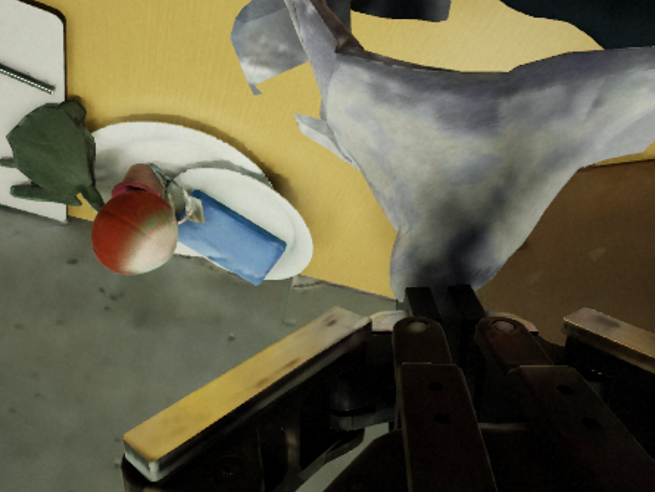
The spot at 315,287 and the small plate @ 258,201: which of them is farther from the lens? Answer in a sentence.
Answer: Depth comparison of the spot at 315,287 and the small plate @ 258,201: the farther is the spot at 315,287.
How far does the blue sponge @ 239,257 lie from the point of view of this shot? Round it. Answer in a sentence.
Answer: Looking through the camera, the blue sponge @ 239,257 is about 60 cm away.
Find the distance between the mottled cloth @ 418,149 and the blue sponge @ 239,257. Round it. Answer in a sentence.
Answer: The blue sponge @ 239,257 lies at a distance from the mottled cloth @ 418,149 of about 48 cm.
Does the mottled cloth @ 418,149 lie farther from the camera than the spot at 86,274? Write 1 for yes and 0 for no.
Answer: 0
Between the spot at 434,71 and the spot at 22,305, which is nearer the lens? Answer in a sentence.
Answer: Between the spot at 22,305 and the spot at 434,71, the lens is nearest to the spot at 434,71.
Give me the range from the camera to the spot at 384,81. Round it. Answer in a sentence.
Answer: Seen from the camera, the spot at 384,81 lies at a depth of 14 cm.
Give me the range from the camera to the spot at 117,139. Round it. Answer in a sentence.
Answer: From the viewpoint of this photo, the spot at 117,139 is 51 cm away.
